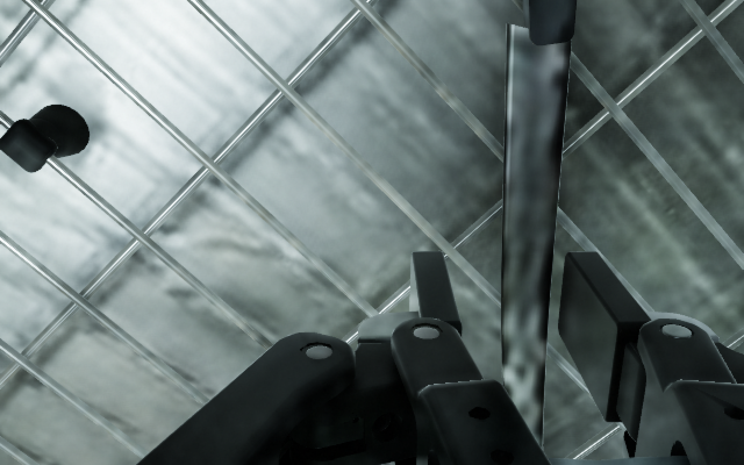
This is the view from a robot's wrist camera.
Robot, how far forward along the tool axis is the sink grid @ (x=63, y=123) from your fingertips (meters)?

That'd be 0.033 m.

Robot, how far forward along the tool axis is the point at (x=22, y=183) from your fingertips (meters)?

That'd be 0.042 m.

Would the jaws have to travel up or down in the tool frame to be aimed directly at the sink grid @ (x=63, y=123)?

Shift up.

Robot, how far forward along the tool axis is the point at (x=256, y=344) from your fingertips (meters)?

That'd be 0.048 m.

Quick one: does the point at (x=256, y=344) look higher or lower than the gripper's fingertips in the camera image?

In the camera image, the point at (x=256, y=344) appears lower than the gripper's fingertips.

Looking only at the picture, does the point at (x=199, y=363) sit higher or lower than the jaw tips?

In the picture, the point at (x=199, y=363) appears lower than the jaw tips.

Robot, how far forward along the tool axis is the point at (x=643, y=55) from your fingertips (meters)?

That'd be 0.039 m.

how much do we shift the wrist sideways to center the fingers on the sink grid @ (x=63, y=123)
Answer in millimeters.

110 mm left or so.

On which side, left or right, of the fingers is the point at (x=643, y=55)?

Right, no doubt.

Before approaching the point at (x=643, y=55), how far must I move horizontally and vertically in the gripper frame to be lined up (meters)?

Move the gripper 0.041 m right and 0.049 m up.

